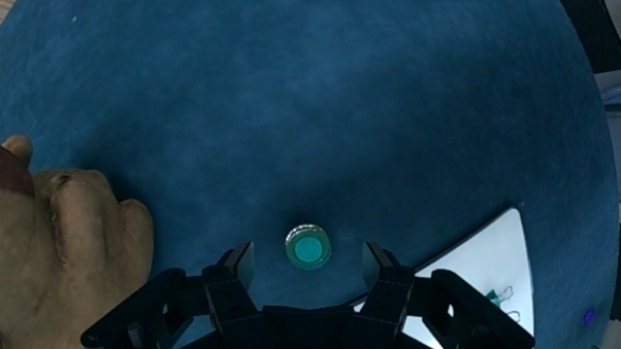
1. distance left right from fingers to pixel (332, 107)?
right: 1.6 cm
2. How far ahead of the fingertips is the teal disc seen at (305, 240), measured along the gripper's pointing direction?
(a) 7.7 cm
(b) 4.4 cm
(c) 2.5 cm
c
3. vertical offset of the teal disc seen at (305, 240) from the tool axis in the gripper's own frame?
up: 0.2 cm
4. Along the line the hand is pointing, how far ahead of the fingertips does pixel (332, 107) lie?
(a) 3.9 cm
(b) 2.4 cm
a
